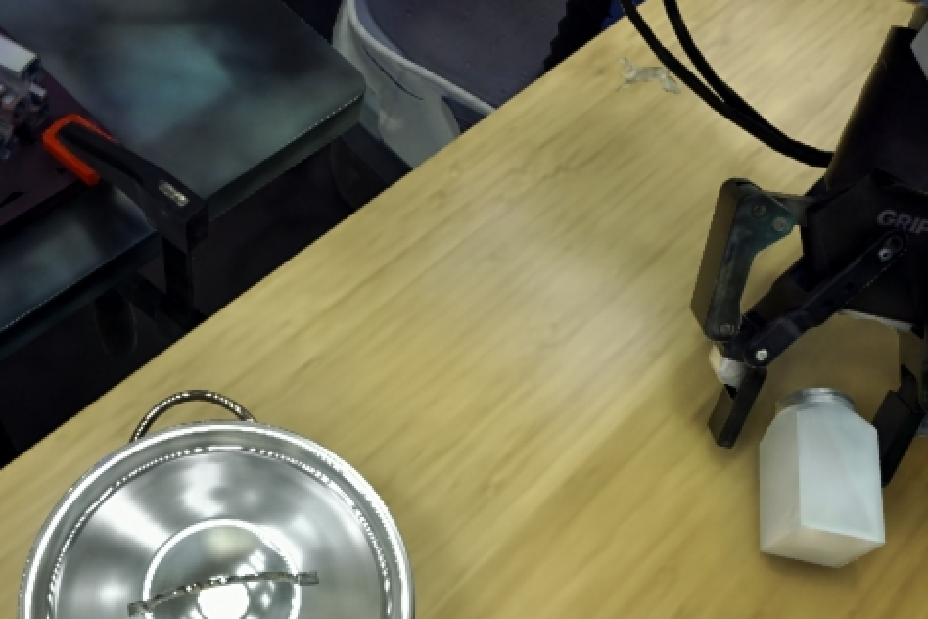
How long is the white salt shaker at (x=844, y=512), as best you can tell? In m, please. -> 0.073 metres
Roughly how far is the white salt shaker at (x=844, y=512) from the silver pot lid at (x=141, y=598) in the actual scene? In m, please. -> 0.264 metres
